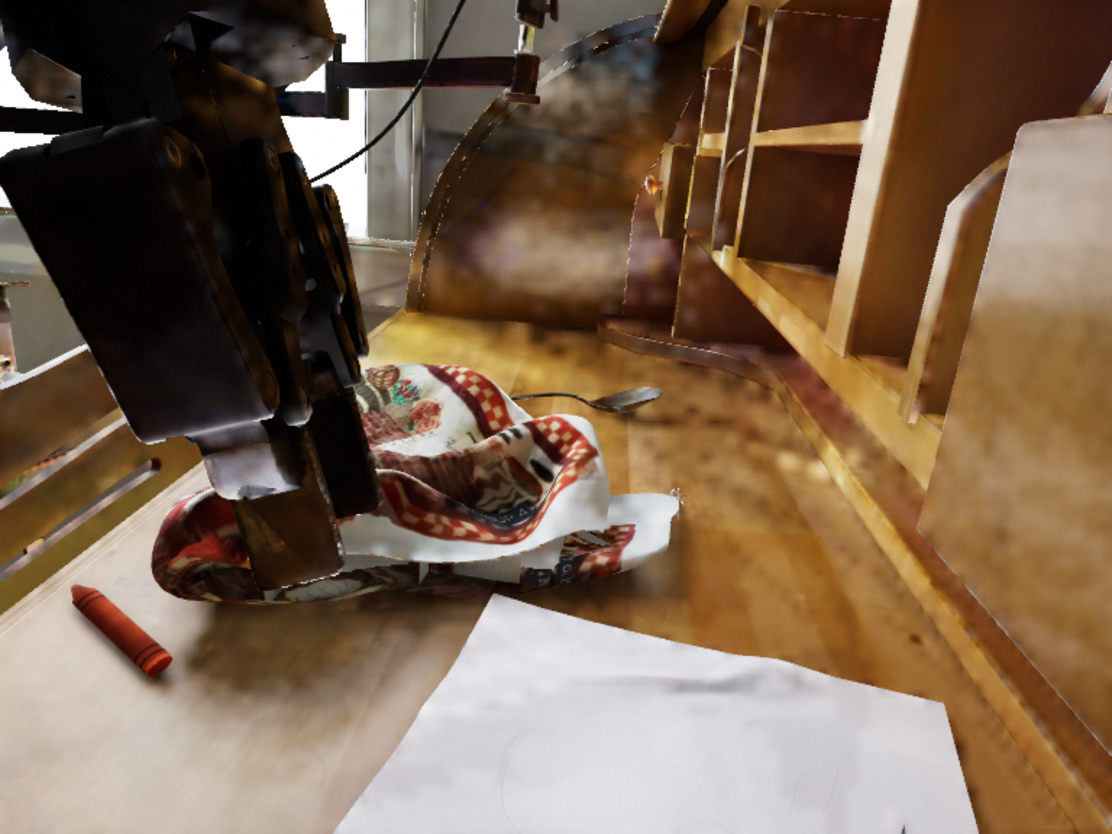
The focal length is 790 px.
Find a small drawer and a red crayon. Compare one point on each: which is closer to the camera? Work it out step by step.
Small drawer: at (684, 180), depth ≈ 69.5 cm
Red crayon: at (118, 634), depth ≈ 35.1 cm
Depths: 35.1 < 69.5
Answer: red crayon
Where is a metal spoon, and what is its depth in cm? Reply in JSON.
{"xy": [618, 406], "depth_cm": 73.1}
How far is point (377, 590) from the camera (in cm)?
39.7
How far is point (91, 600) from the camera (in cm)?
37.2
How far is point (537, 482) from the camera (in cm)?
49.3
